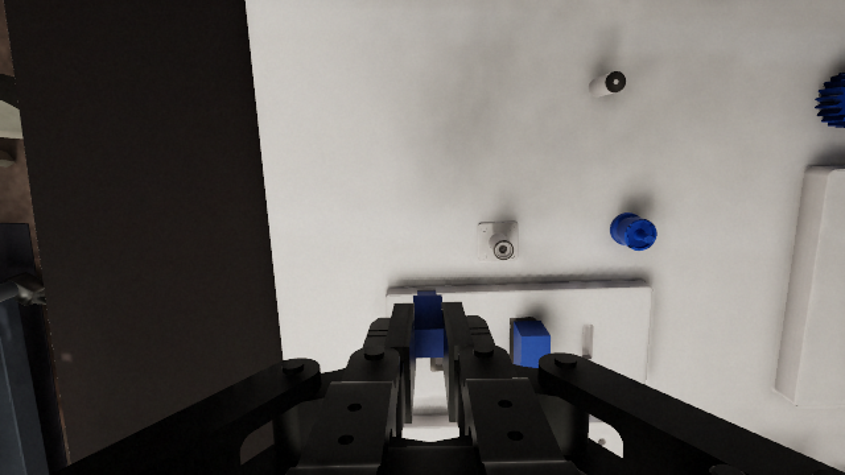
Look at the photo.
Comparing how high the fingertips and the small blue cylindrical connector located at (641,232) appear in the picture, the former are lower.
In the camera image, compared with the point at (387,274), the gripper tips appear lower.
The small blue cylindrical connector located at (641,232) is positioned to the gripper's right.
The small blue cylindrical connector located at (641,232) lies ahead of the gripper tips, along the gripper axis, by 4.4 cm.
